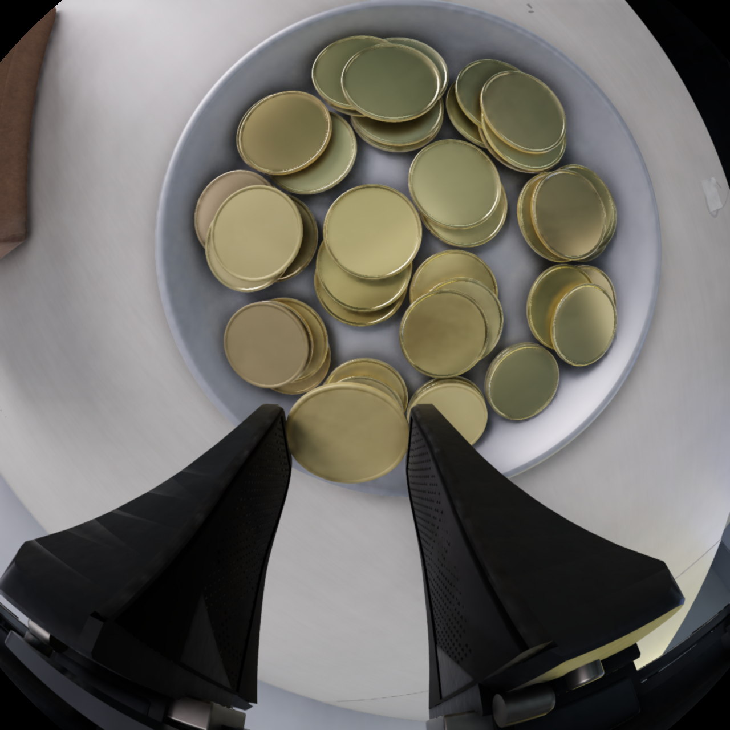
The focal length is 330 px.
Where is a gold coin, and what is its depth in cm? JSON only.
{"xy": [369, 418], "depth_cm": 8.3}
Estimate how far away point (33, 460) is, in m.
0.173
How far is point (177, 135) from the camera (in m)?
0.098
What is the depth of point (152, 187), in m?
0.106
